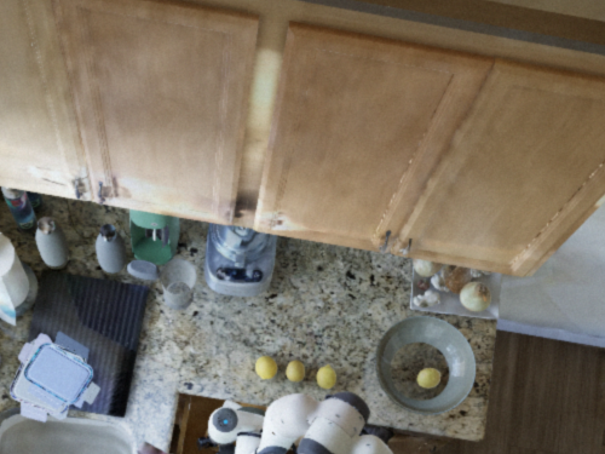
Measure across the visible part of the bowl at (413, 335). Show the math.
Actual size ≈ 29.0 cm
Opposite edges: (375, 365), (475, 365)
Apparent size = 475 - 375 = 100 px
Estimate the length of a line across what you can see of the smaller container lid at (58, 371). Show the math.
Actual size ≈ 21.1 cm
Opposite edges: (48, 335), (68, 404)
Apparent size = sqrt((68 - 48)^2 + (404 - 335)^2) = 72 px
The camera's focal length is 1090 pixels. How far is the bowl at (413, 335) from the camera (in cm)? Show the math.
Depth = focal length * actual size / apparent size = 1090 * 29.0 / 100 = 316.1 cm
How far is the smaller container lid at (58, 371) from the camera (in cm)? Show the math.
Depth = focal length * actual size / apparent size = 1090 * 21.1 / 72 = 319.4 cm
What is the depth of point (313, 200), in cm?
254.0
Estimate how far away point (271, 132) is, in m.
2.228
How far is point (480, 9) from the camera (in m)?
2.225
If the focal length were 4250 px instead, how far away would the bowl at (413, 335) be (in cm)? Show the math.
Depth = focal length * actual size / apparent size = 4250 * 29.0 / 100 = 1232.5 cm
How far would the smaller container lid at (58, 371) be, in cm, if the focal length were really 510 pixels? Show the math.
Depth = focal length * actual size / apparent size = 510 * 21.1 / 72 = 149.5 cm
